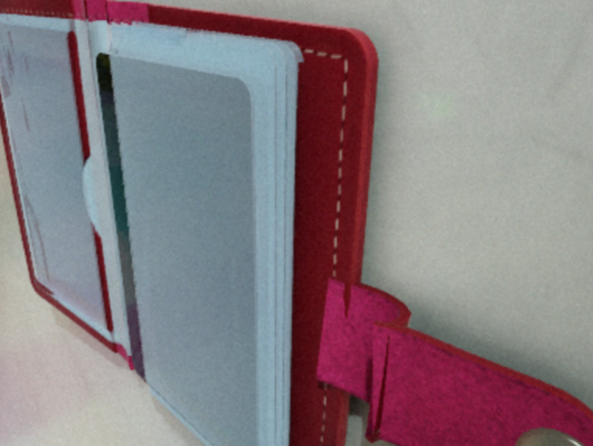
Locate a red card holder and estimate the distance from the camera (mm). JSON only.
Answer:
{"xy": [298, 314], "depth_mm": 112}

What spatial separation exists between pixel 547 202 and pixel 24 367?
29.4 cm

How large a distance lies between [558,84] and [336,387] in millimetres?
63

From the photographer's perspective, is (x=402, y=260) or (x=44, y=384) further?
(x=44, y=384)

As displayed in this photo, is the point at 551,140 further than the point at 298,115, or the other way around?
the point at 298,115

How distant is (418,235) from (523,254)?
0.052 ft

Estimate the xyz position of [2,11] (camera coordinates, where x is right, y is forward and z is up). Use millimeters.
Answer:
(-86, 168, 62)

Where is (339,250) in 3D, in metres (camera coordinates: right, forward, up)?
(0.007, 0.100, -0.005)

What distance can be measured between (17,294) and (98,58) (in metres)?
0.181

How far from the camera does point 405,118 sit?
0.089m

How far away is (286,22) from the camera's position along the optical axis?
0.313 feet

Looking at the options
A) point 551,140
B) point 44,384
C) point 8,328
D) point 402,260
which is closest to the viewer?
point 551,140

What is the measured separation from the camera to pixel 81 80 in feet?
0.493

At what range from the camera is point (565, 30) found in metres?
0.071

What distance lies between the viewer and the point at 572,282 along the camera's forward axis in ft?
0.256

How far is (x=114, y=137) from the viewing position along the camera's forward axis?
134 millimetres

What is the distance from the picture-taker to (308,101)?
9.6 centimetres

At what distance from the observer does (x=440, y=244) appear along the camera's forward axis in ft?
0.297
